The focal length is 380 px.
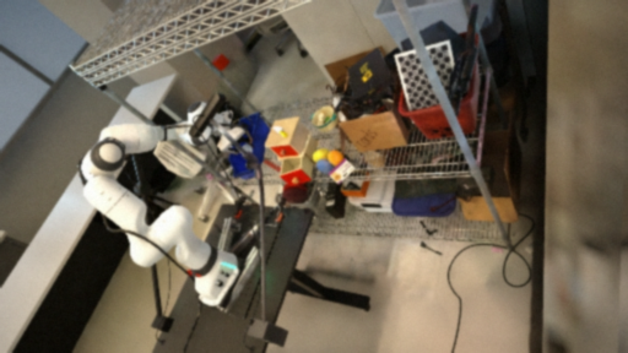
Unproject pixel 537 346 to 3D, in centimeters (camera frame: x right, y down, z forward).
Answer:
(92.2, 70.0, 157.5)

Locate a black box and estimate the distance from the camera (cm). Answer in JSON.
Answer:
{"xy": [375, 59], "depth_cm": 155.8}

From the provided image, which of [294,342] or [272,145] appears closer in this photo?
[272,145]

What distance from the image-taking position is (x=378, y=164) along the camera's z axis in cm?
212.9

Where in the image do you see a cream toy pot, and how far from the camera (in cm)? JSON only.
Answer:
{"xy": [315, 120], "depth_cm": 193.7}

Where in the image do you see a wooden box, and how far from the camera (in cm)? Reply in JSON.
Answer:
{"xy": [294, 132], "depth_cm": 167.6}

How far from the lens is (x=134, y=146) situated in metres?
1.39

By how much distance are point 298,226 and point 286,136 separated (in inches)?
15.42

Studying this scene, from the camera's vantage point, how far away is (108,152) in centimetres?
124.5

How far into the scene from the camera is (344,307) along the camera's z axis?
7.022ft

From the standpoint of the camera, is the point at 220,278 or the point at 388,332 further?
the point at 388,332

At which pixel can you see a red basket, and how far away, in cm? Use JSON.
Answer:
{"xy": [464, 74], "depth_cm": 118.7}

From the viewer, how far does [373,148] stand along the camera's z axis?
1.65 meters

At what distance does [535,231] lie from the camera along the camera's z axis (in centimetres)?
181.7

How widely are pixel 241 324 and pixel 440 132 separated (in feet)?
3.52

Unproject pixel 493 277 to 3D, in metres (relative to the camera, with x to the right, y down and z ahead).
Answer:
(0.849, 0.478, 1.806)

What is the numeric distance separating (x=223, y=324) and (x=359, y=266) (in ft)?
3.06

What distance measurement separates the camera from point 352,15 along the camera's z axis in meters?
2.32

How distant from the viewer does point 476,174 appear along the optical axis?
4.437 ft

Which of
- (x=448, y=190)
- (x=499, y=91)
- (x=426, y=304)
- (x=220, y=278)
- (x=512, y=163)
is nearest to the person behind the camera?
(x=220, y=278)

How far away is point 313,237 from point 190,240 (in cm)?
122.6
